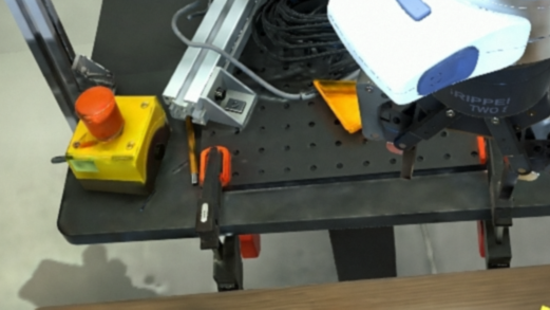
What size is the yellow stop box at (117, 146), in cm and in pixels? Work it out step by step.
Real size ≈ 9.6 cm
Endpoints: (109, 191), (127, 96)
Apparent size = sqrt((127 - 109)^2 + (191 - 96)^2) = 97 px
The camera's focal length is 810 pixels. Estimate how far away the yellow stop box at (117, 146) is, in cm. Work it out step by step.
Distance = focal length * real size / apparent size = 810 * 9.6 / 97 = 80.2 cm
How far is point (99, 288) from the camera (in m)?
1.54
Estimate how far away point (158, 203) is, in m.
0.79
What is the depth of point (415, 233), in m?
1.52
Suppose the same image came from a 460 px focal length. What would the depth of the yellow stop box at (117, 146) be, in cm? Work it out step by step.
Distance = focal length * real size / apparent size = 460 * 9.6 / 97 = 45.5 cm
